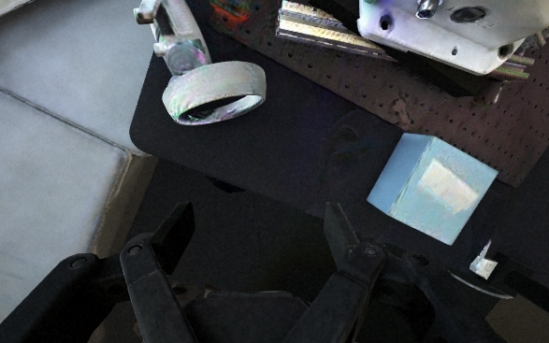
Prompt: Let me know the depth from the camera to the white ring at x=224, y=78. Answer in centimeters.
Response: 17.5 cm

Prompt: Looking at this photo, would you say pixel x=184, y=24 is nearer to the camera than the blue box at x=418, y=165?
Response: yes

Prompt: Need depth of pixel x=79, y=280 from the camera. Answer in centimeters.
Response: 7.8 cm

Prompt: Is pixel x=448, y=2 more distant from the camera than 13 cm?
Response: yes

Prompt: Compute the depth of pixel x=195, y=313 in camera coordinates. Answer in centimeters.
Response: 6.9 cm

